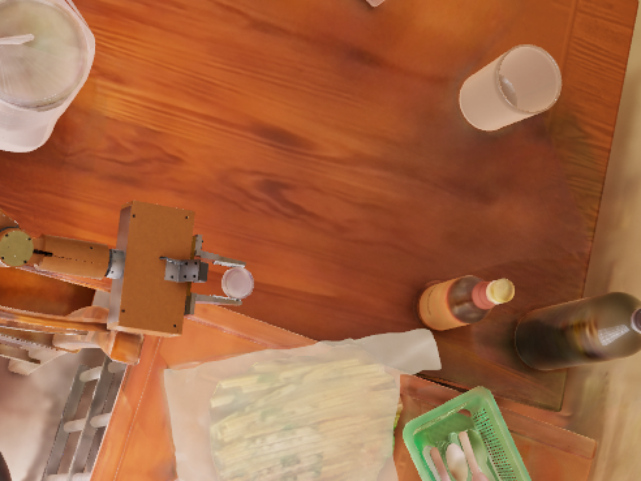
Input: Looking at this photo, what's the depth of the sauce bottle located at [460, 297]?
(A) 7.49 metres
(B) 2.45 metres
(C) 4.28 metres
(D) 1.40 metres
Output: (B) 2.45 metres
Input: Looking at this photo, what's the depth of the dark bottle located at [602, 321]?
(A) 4.75 metres
(B) 9.48 metres
(C) 2.38 metres
(D) 18.94 metres
Output: (C) 2.38 metres
Input: Looking at this photo, what's the depth of the surface at [156, 39]?
(A) 1.45 metres
(B) 2.53 metres
Output: (B) 2.53 metres
Input: Looking at this photo, what's the depth of the surface at [588, 142]?
(A) 2.72 metres
(B) 4.04 metres
Output: (A) 2.72 metres
Input: Looking at this photo, what's the depth of the plastic bag located at [52, 77]?
(A) 2.27 metres
(B) 3.75 metres
Output: (A) 2.27 metres
